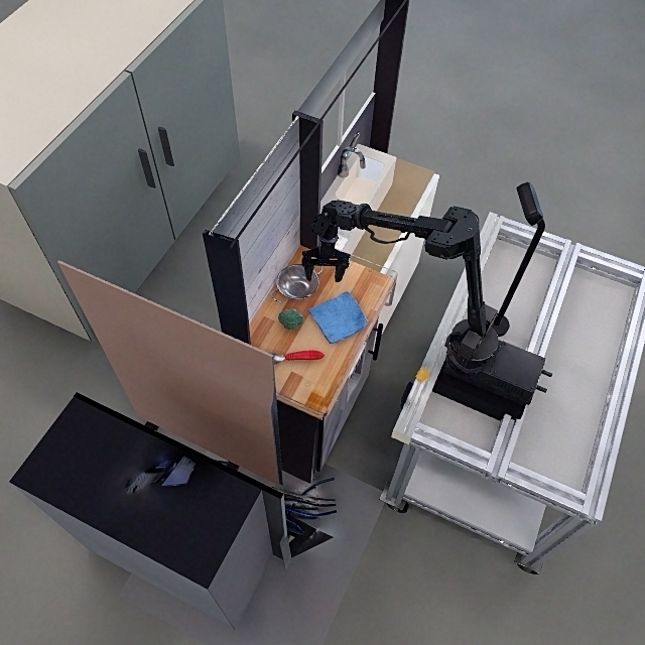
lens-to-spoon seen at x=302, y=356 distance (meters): 1.42
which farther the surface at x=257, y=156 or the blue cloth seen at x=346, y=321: surface at x=257, y=156
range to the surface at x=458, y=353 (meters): 1.32
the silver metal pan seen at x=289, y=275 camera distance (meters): 1.54
